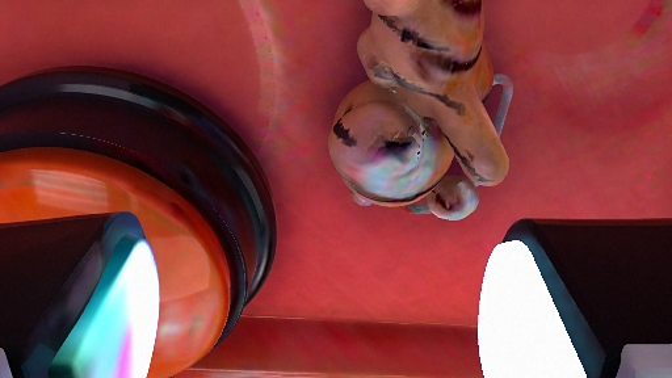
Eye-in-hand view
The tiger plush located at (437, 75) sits 110 millimeters from the camera.
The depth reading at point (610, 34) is 135 millimeters.
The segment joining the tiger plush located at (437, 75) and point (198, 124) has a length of 58 millimeters.
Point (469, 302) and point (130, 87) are 117 millimeters apart.
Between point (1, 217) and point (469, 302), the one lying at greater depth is point (469, 302).
